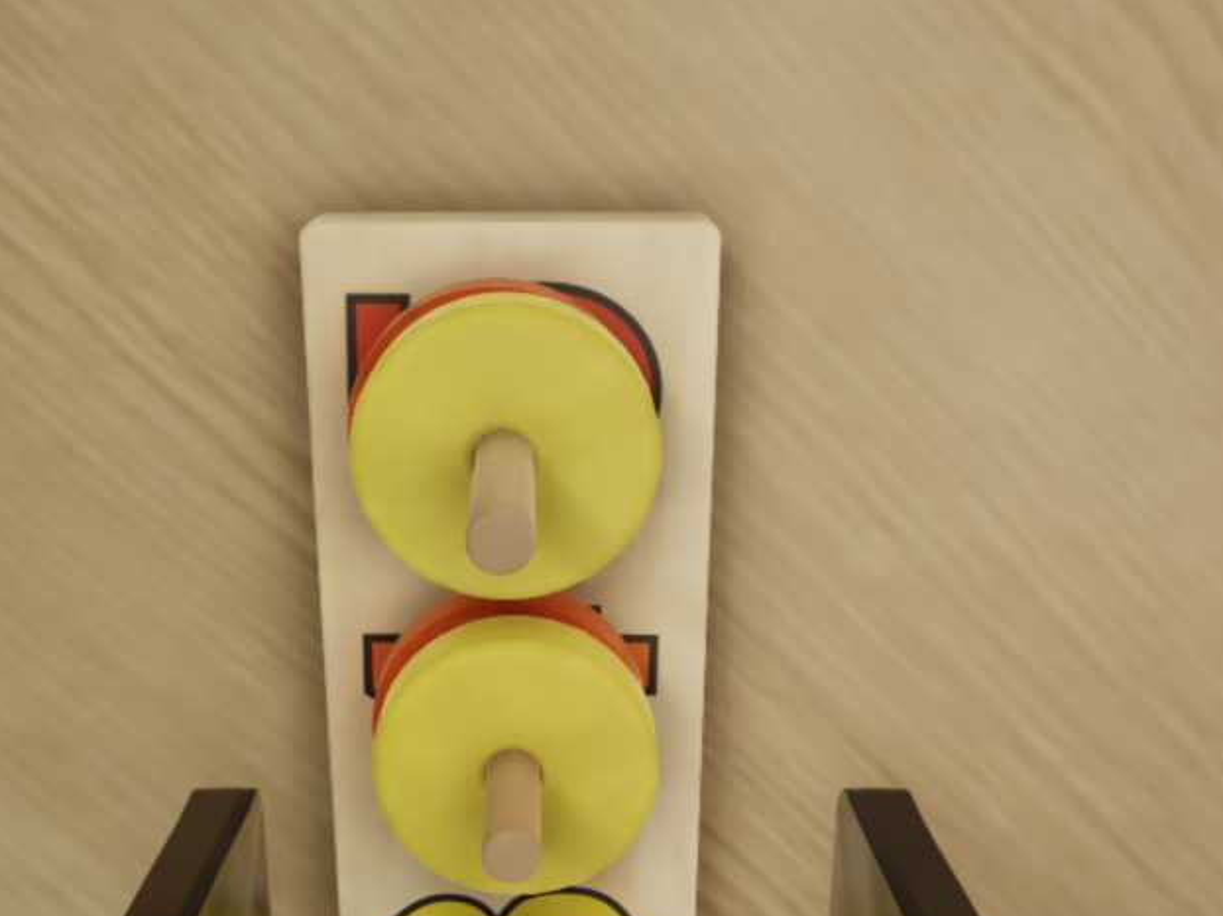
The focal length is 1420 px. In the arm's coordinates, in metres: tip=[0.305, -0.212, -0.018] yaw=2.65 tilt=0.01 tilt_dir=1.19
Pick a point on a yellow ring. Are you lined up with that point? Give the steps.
Yellow ring: at (490, 702)
Where the gripper would land: (551, 770)
Error right in the image ≈ -0.007 m
Error up in the image ≈ 0.010 m
Image right, in the arm's axes = (cos(yaw), sin(yaw)) = (cos(2.65), sin(2.65)) = (-0.882, 0.472)
Image up, in the arm's axes = (-sin(yaw), cos(yaw)) = (-0.472, -0.882)
Move = error right * image right + error up * image up = -0.007 * (-0.882, 0.472) + 0.010 * (-0.472, -0.882) = (0.001, -0.012) m
New position = tip + move = (0.305, -0.212) + (0.001, -0.012) = (0.306, -0.224) m
Length of the move = sqrt(0.001^2 + (-0.012)^2) = 0.012 m
Lined up (within 0.02 m)? 0.012 < 0.02, so yes
